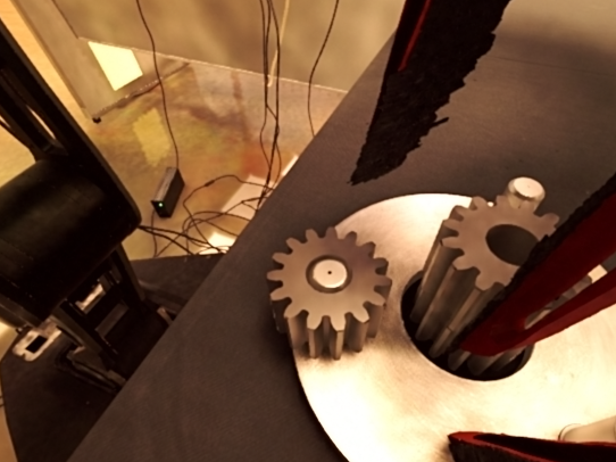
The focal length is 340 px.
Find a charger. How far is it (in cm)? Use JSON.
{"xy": [169, 186], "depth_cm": 138.5}
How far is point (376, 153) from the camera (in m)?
0.106
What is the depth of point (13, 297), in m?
0.318
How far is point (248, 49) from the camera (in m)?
1.262
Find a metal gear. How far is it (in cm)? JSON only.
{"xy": [316, 323], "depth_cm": 10.2}
